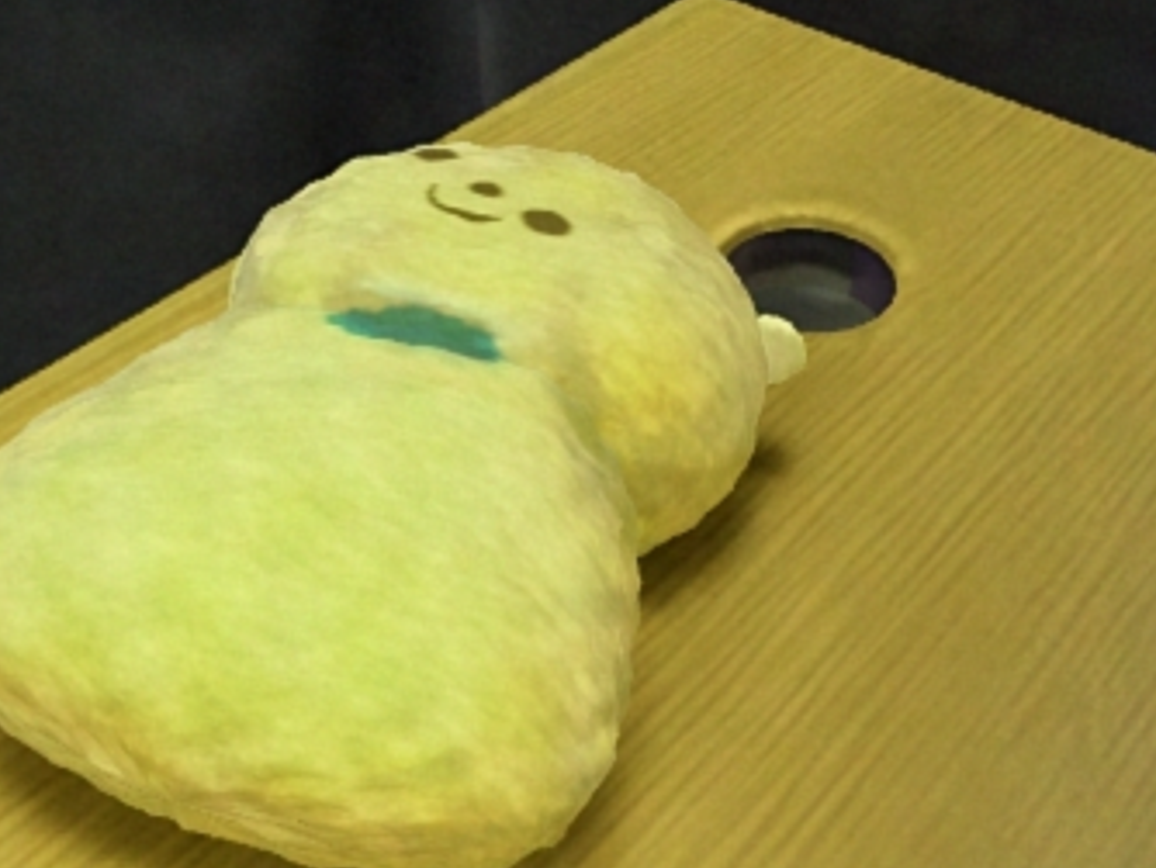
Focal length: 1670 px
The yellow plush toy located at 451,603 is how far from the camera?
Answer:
About 31.4 centimeters from the camera.
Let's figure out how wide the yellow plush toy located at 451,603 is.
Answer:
I'd put it at 11.9 centimeters.
